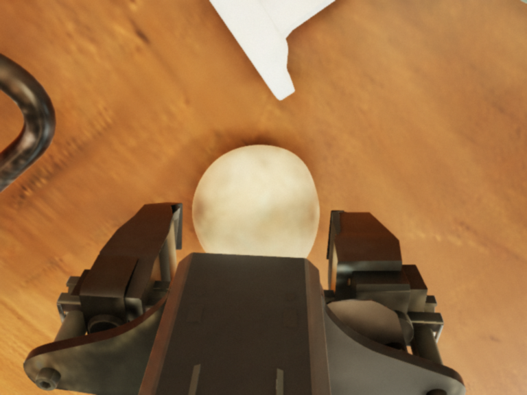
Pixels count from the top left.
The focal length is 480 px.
<question>Lateral offset direction of the point at (89, 10) relative to the TCP: left or right?
[A] right
[B] left</question>
<answer>B</answer>
<question>If we only count the gripper's forward direction, how far is the point at (89, 10) from the fingertips?
[A] 1.2 cm
[B] 2.5 cm</question>
<answer>B</answer>
<question>What's the left-right, up-down, front-back correction to get the jaws on the point at (333, 42)?
[A] right by 2.6 cm, up by 5.6 cm, forward by 2.6 cm
[B] left by 2.6 cm, down by 5.6 cm, forward by 2.6 cm
[C] right by 2.6 cm, down by 5.6 cm, forward by 2.6 cm
[D] left by 2.6 cm, up by 5.6 cm, forward by 2.6 cm</question>
<answer>A</answer>
<question>which direction should the robot hand go, and how much, to face the point at (507, 271) straight on
[A] right by 11.0 cm, down by 4.3 cm
[B] right by 11.0 cm, up by 4.3 cm
[C] left by 11.0 cm, down by 4.3 cm
[D] left by 11.0 cm, up by 4.3 cm</question>
<answer>A</answer>
<question>What's the image-vertical offset of the point at (89, 10) from the gripper's line in the wrist camera?
[A] up by 6.6 cm
[B] down by 6.6 cm</question>
<answer>A</answer>
<question>Tell me how much farther the gripper must advance to line up with the point at (507, 271).
[A] 1.2 cm
[B] 2.6 cm</question>
<answer>B</answer>
